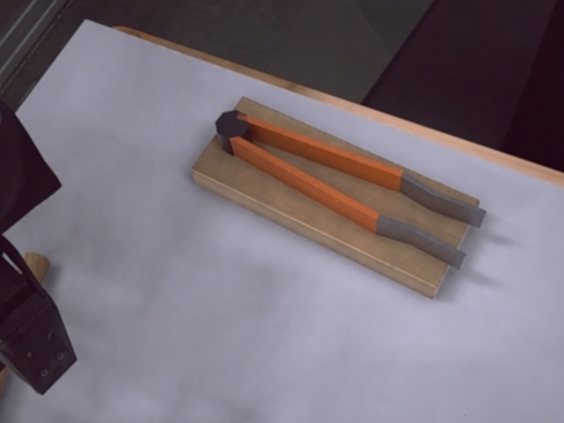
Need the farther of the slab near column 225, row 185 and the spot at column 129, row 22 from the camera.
The spot at column 129, row 22

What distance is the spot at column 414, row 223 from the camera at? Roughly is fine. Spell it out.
Forty-eight centimetres

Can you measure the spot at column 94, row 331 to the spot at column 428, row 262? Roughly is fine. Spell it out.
Twenty-four centimetres

